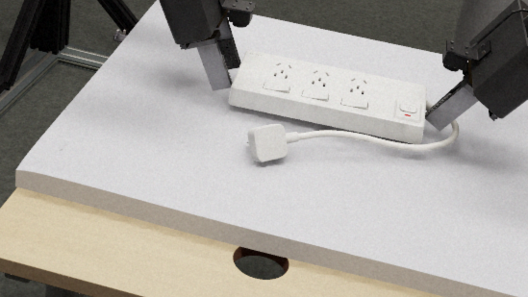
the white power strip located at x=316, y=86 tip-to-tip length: 8.5 inches
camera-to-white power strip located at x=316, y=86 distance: 39.9 inches
